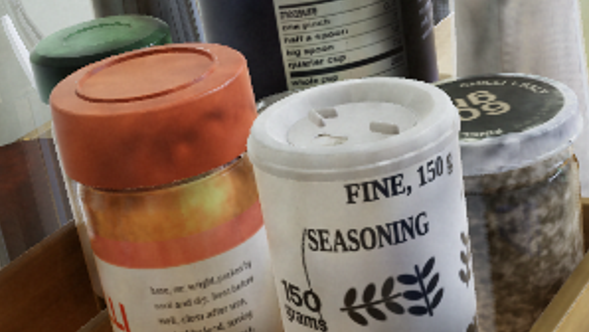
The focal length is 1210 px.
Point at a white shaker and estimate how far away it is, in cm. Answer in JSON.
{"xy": [394, 214], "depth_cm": 27.1}
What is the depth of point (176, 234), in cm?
32.3
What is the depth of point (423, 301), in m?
0.282
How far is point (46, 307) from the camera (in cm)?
42.6
